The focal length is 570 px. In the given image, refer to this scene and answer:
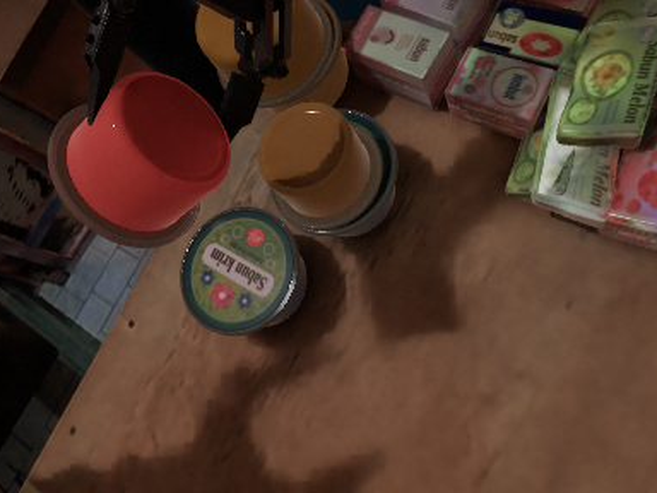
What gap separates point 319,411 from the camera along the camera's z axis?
19.78 inches

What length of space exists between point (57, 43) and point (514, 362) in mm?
1268

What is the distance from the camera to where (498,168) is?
0.503 meters

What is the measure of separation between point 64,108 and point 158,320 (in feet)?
3.349

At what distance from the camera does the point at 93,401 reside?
582 mm

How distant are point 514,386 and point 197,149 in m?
0.305

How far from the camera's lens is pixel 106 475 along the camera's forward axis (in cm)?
55.6

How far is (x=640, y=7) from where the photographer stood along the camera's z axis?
0.445m

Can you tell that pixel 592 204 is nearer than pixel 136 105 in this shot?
No

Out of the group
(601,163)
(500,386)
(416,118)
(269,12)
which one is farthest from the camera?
(416,118)

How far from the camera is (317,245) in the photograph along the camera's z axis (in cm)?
54.2

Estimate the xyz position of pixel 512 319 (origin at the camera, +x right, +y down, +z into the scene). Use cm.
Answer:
(14.9, 5.9, 46.9)

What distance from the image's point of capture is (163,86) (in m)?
0.325

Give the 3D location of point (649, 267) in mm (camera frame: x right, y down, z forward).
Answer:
(246, 16, 446)

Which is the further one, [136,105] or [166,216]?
[166,216]

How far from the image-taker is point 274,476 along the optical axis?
1.644ft

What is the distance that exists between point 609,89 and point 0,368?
156.6cm
